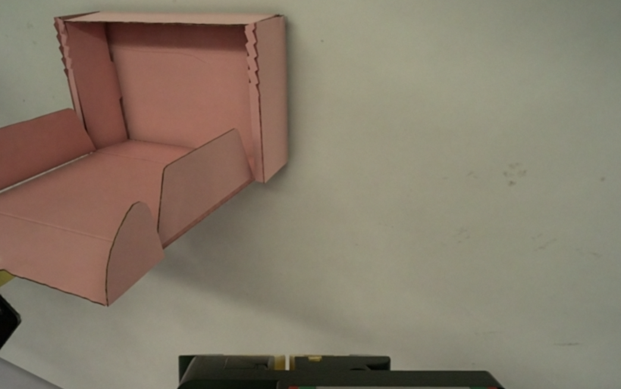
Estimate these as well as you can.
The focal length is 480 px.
Estimate the distance that separates the pink cardboard box at pixel column 212, row 143 and the spot at pixel column 312, row 16. Use a full sentence. -> Measured in 3D, the distance from the pink cardboard box at pixel column 212, row 143 to the spot at pixel column 312, row 16 is 0.104 m.
Which is at less depth: the pink cardboard box at pixel column 212, row 143 or the spot at pixel column 562, row 266? Use a full sentence. -> Weighing the pink cardboard box at pixel column 212, row 143 against the spot at pixel column 562, row 266 for camera distance, the nearer is the pink cardboard box at pixel column 212, row 143.
Tell me the distance from the viewpoint to the spot at pixel column 608, row 283. Use a full sentence. -> The camera is separated from the spot at pixel column 608, row 283 by 0.298 m.
By what amount is the spot at pixel column 105, row 118 deeper than the spot at pixel column 233, row 379? Use a full sentence. -> Relative to the camera, the spot at pixel column 105, row 118 is deeper than the spot at pixel column 233, row 379 by 0.266 m.
Tell me the distance from the viewpoint to the spot at pixel column 312, row 16. Use a full sentence. -> The spot at pixel column 312, row 16 has a depth from the camera of 0.300 m.
What's the depth to the spot at pixel column 532, row 227? Use a full sentence. -> The spot at pixel column 532, row 227 is at a depth of 0.302 m.
Depth reading at the spot at pixel column 99, row 168? Use a full sentence. -> The camera sees the spot at pixel column 99, row 168 at a depth of 0.331 m.
